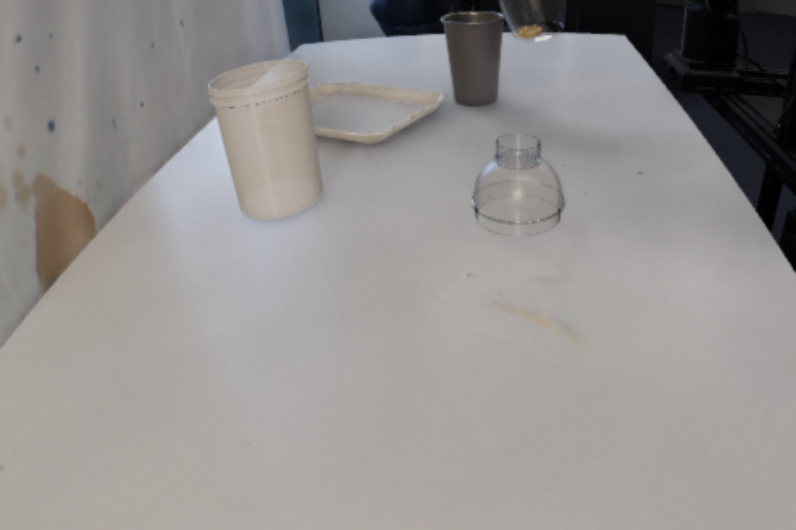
depth from camera for the frosted plastic cup at (252, 126)
Answer: 515 millimeters from the camera.
Along the viewing direction, how far away is the white tray?
Answer: Approximately 803 millimeters.
Can you tell how far the silver metal cup at (470, 60) is from the camera?
Answer: Around 768 millimeters.
In this image, is the clear dome cap narrower than 50 millimeters?
Answer: no
i need the depth for the clear dome cap
Answer: 521 millimeters from the camera.
